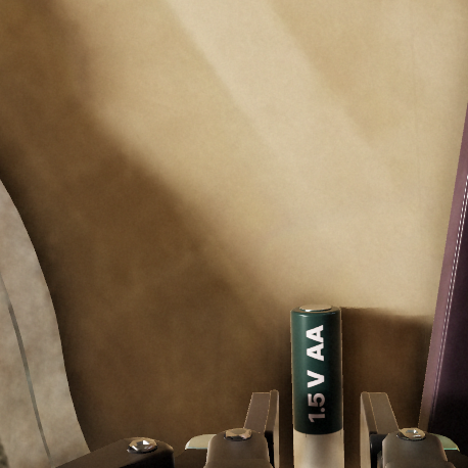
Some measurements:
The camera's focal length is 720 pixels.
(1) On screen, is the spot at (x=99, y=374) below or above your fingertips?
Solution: Above
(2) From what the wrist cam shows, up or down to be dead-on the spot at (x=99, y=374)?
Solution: Up
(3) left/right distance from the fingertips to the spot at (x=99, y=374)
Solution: Left 6.1 centimetres
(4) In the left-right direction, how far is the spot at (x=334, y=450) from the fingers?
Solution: Right 0.4 centimetres
